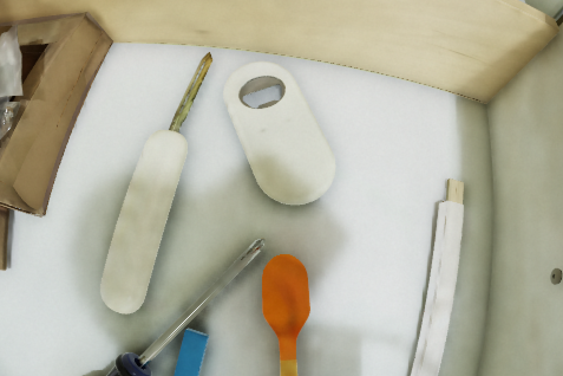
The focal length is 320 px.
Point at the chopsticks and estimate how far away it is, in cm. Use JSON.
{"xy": [440, 276], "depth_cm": 17.8}
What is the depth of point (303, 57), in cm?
22.1
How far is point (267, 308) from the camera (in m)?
0.147
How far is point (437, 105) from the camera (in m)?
0.219
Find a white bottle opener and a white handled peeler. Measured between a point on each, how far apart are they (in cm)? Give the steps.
White bottle opener: pixel (300, 157), depth: about 19.0 cm
White handled peeler: pixel (136, 261), depth: about 16.1 cm
Offset in the image plane: about 10.7 cm
Depth offset = 19.0 - 16.1 = 2.9 cm
Distance = sqrt(offset in the image plane^2 + depth offset^2) = sqrt(10.7^2 + 2.9^2) = 11.1 cm
